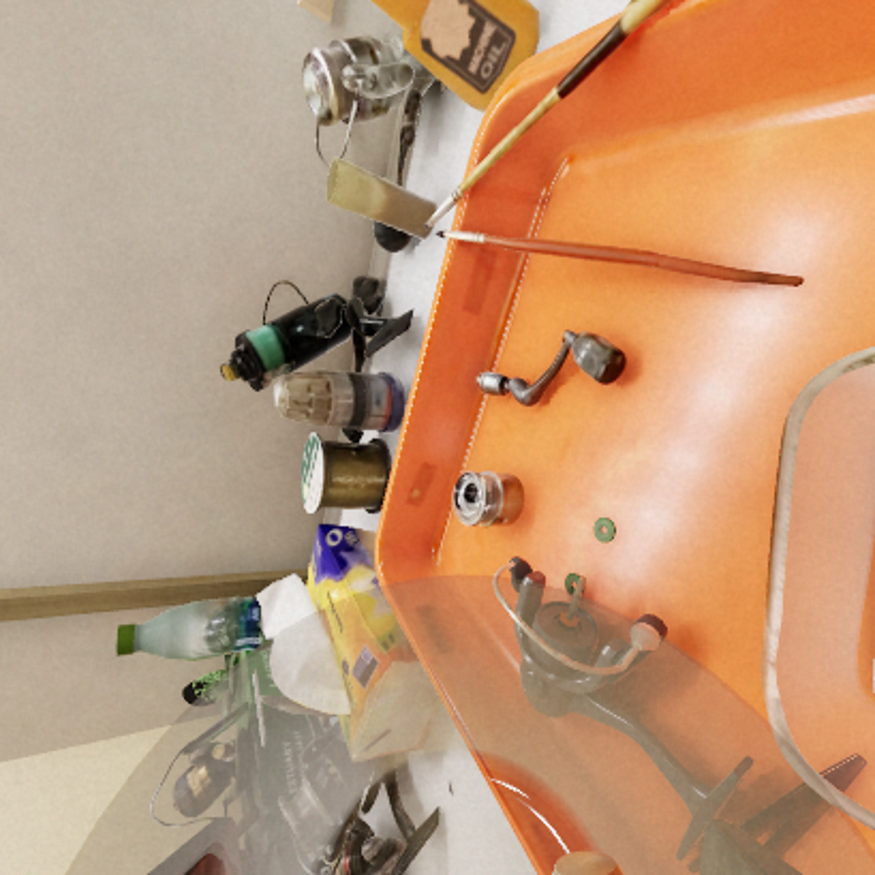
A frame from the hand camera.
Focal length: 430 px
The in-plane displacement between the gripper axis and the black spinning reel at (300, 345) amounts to 4.8 inches left and 5.0 inches up.
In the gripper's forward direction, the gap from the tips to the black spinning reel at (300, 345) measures 12.2 inches.
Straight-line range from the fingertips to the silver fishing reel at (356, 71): 16.6 inches.
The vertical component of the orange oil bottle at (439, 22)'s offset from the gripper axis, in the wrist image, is 11.2 inches up.
